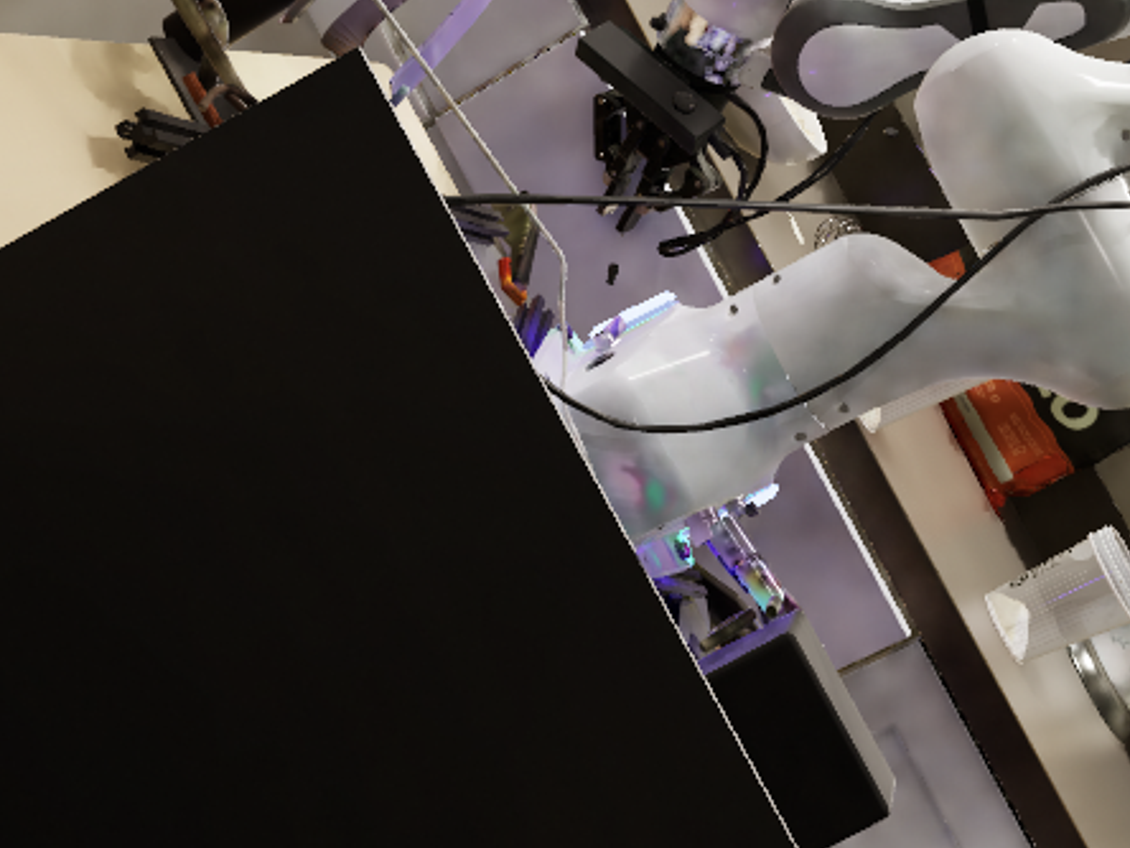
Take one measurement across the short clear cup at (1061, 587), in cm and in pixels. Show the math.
Actual span ~ 7.9 cm
Opposite edges: (1048, 560), (1087, 639)
Span in pixels = sqrt((1087 - 1048)**2 + (639 - 560)**2) = 88 px
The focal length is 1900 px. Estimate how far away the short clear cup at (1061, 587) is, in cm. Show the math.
Distance = focal length * actual span / span in pixels = 1900 * 7.9 / 88 = 170.6 cm
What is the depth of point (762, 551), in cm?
167.8
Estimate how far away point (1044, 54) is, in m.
1.192
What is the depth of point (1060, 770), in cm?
170.3
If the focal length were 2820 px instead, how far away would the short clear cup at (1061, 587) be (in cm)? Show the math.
Distance = focal length * actual span / span in pixels = 2820 * 7.9 / 88 = 253.2 cm
